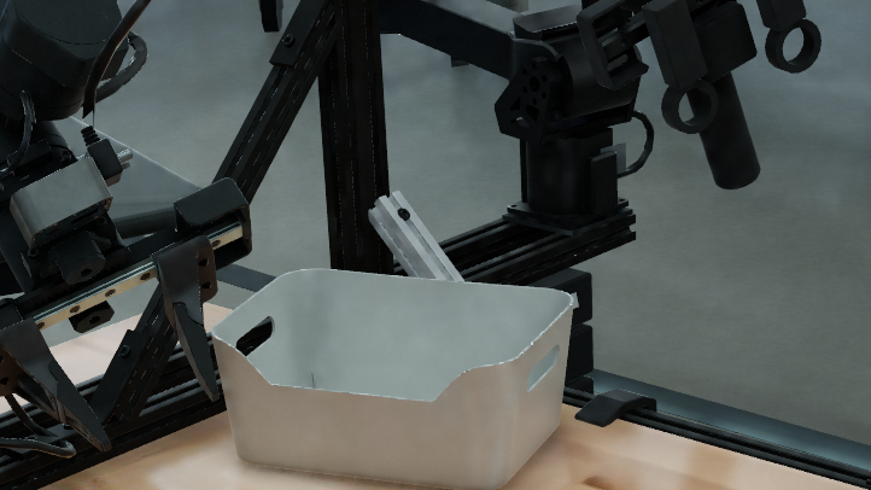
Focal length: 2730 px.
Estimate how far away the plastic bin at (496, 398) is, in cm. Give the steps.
Actual span ≈ 20.7 cm
Opposite edges: (217, 364), (563, 394)
Span in the image = √((563 − 217)² + (394 − 364)²) = 347 px
Depth = focal length × actual span / span in the image = 2730 × 20.7 / 347 = 162.9 cm
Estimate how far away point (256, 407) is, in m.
1.610
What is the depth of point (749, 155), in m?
1.847
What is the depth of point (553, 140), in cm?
193.4
